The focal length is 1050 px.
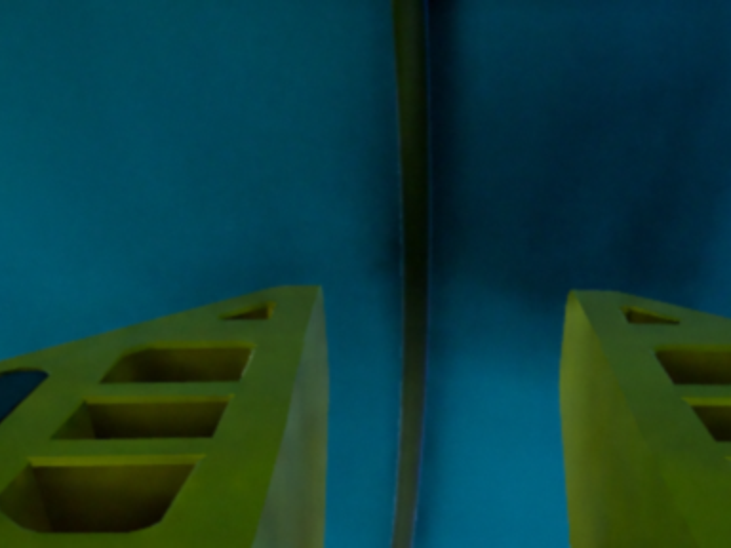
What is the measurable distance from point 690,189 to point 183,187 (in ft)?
0.170

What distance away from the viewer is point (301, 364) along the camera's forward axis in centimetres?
8.6

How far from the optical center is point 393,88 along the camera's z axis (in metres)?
0.099

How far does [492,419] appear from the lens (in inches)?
5.32

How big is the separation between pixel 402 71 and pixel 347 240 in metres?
0.025

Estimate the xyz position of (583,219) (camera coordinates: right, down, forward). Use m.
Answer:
(0.023, -0.006, 0.110)

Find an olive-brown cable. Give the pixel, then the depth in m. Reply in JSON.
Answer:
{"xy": [412, 151], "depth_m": 0.100}

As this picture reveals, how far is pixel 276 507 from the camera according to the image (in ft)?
0.217

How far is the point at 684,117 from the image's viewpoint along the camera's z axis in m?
0.100

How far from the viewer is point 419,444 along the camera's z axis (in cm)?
13.4

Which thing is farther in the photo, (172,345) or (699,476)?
(172,345)

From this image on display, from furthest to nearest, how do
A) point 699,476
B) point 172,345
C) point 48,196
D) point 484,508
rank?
point 484,508 > point 48,196 > point 172,345 > point 699,476

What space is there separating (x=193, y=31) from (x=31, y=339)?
0.049 metres

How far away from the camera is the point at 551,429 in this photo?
0.136 metres

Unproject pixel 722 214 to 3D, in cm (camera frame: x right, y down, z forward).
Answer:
(3.7, -0.6, 10.9)

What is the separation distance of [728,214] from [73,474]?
7.2 centimetres

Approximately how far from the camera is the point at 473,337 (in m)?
0.124

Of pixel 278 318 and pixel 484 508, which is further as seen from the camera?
pixel 484 508
